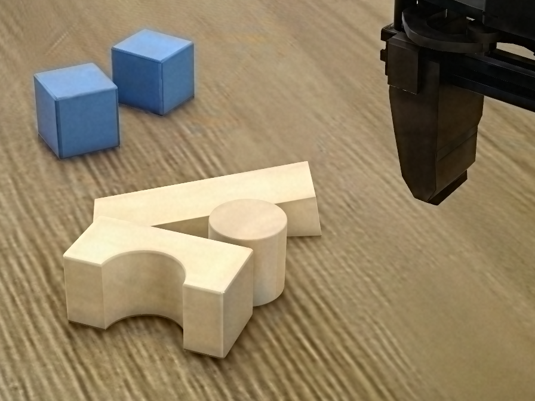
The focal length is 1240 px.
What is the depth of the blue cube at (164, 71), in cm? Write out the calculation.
True size: about 3.9 cm
Endpoints: (111, 72), (194, 71)
Apparent size = sqrt((194 - 111)^2 + (72 - 71)^2) = 83 px
Depth = focal length * true size / apparent size = 1240 * 3.9 / 83 = 58.3 cm
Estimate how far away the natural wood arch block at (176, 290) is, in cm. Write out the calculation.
True size: about 6.8 cm
Endpoints: (63, 265), (252, 307)
Apparent size = sqrt((252 - 63)^2 + (307 - 265)^2) = 194 px
Depth = focal length * true size / apparent size = 1240 * 6.8 / 194 = 43.5 cm
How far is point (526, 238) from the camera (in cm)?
50.5
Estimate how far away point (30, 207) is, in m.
0.513
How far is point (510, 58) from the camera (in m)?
0.345
